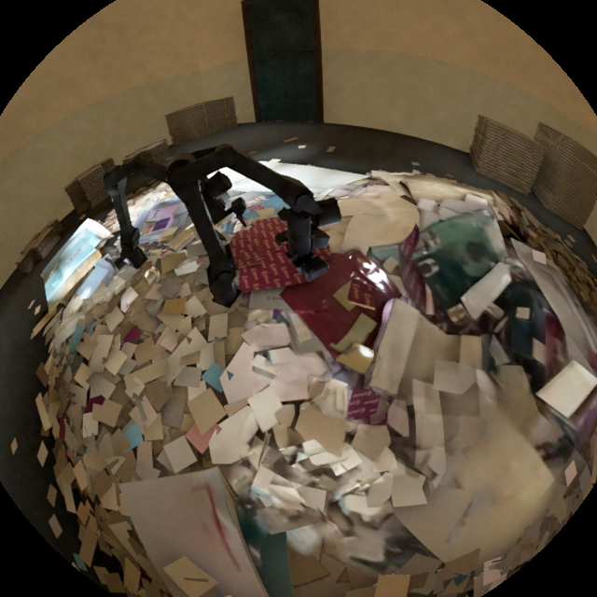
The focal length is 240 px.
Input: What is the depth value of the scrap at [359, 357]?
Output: 568 millimeters.
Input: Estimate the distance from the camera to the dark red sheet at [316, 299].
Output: Close to 673 millimeters.
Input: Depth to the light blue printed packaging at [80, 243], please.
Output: Around 831 millimeters.
